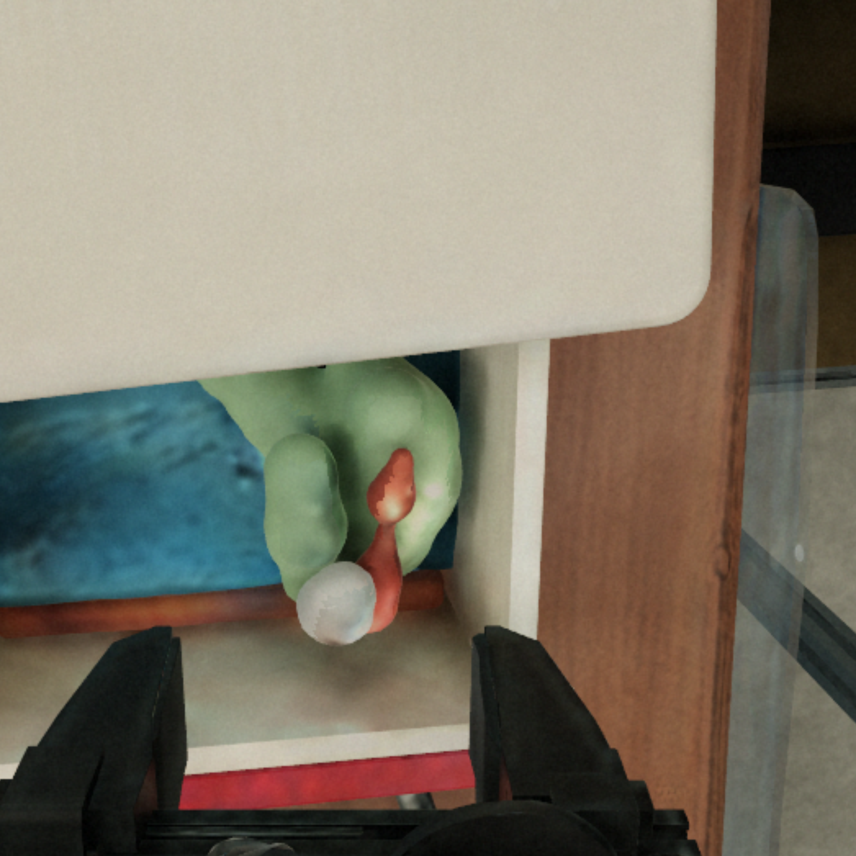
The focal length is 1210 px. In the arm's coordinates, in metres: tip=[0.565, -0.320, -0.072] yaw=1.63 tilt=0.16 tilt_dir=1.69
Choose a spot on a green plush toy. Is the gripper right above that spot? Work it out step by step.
Green plush toy: at (326, 431)
Spot straight below the gripper: (315, 624)
Gap right in the picture ≈ 0.004 m
Gap up in the picture ≈ 0.034 m
Picture right, in the arm's axes = (cos(yaw), sin(yaw)) = (cos(1.63), sin(1.63)) = (-0.059, 0.998)
Picture up, in the arm's axes = (-sin(yaw), cos(yaw)) = (-0.998, -0.059)
Move = gap right × picture right + gap up × picture up = 0.004 × (-0.059, 0.998) + 0.034 × (-0.998, -0.059) = (-0.034, 0.002) m
New position = tip + move = (0.565, -0.320) + (-0.034, 0.002) = (0.531, -0.318) m
Distance to move = √((-0.034)² + 0.002²) = 0.034 m
Lined up (within 0.02 m)? 0.034 ≥ 0.02, so no
